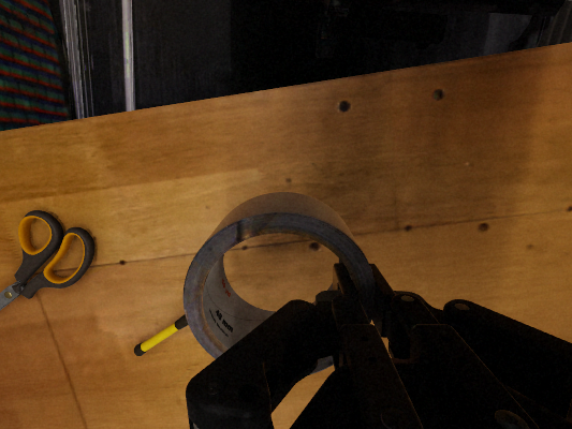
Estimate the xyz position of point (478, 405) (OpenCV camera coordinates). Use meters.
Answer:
(0.044, 0.044, 0.069)

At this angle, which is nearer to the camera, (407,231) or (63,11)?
(407,231)

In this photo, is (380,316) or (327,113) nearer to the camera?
(380,316)

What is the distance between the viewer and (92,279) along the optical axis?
29.3 centimetres

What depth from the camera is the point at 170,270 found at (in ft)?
0.954

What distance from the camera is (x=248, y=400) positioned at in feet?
0.263

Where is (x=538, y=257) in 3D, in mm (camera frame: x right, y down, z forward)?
(240, 41, 288)

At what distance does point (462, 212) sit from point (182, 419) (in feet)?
1.228

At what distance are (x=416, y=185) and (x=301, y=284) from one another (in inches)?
5.73

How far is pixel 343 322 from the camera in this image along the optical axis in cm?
10.6

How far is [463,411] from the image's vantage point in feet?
0.237

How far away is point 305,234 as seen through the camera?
13.5 centimetres

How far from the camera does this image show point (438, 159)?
0.268 m

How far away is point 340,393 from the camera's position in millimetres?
80

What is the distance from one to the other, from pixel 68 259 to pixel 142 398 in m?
0.178

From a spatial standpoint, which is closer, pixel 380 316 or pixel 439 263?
pixel 380 316

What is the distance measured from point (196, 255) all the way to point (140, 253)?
0.598ft
